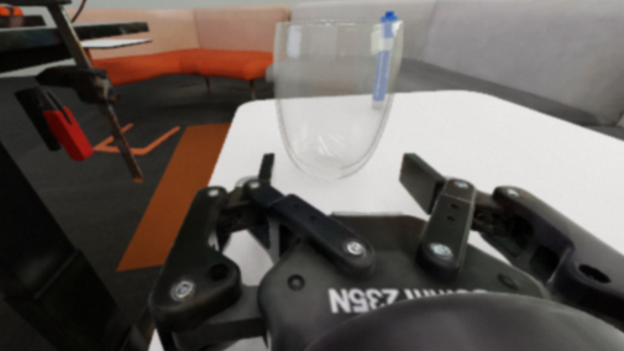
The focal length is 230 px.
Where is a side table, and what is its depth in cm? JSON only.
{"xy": [87, 47], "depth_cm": 118.9}
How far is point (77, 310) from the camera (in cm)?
35.2
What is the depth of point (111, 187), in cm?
119.3
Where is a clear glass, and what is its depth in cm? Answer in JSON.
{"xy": [337, 79], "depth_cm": 13.2}
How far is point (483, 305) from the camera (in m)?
0.04
